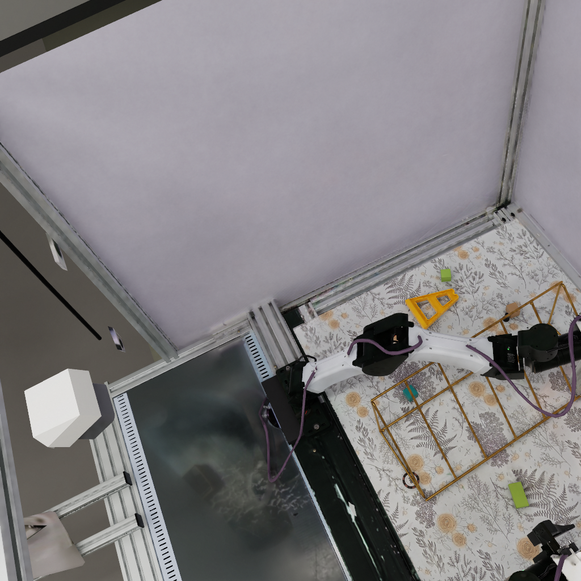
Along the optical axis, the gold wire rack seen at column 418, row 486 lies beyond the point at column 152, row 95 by 1.0ft.
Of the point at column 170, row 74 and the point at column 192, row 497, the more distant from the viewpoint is the point at column 192, row 497.
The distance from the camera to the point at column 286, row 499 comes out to 4.8ft.
